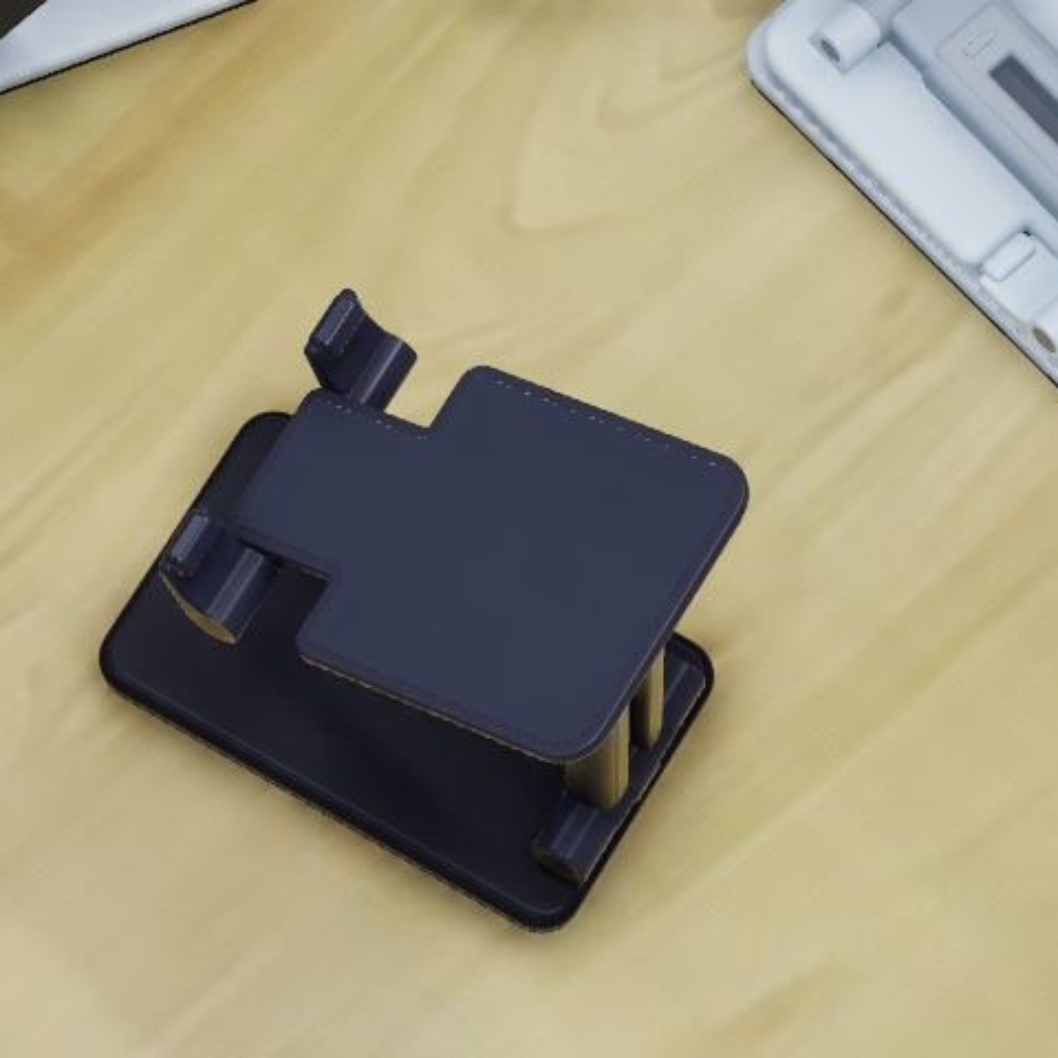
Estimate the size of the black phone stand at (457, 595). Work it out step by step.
Real size ≈ 11.3 cm
Endpoints: (220, 459), (689, 729)
Size in the image = √((689 - 220)² + (729 - 459)²) = 541 px
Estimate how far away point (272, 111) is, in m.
1.293
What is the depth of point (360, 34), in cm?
129.9
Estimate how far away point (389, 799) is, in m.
1.234
